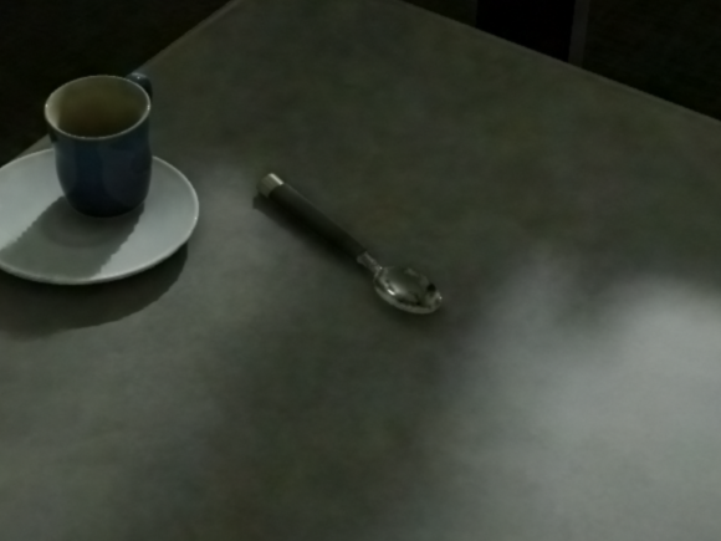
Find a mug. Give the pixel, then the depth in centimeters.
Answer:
(96, 167), 120.3 centimeters

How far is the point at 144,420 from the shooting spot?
111.2 cm

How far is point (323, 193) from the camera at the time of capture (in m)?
1.277

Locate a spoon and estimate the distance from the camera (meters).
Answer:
(393, 290), 1.202 meters

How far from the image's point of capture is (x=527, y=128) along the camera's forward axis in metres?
1.340

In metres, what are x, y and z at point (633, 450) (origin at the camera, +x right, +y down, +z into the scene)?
(0.152, 0.100, 1.105)

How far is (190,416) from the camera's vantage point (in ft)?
3.661

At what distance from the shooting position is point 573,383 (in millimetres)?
1146

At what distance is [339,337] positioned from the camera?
1170 millimetres

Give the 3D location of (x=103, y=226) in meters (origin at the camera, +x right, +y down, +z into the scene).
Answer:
(-0.156, -0.027, 1.232)

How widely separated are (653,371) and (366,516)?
20.6 cm

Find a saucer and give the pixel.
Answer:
(18, 224)

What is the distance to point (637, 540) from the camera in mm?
1053

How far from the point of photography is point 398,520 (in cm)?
105.9
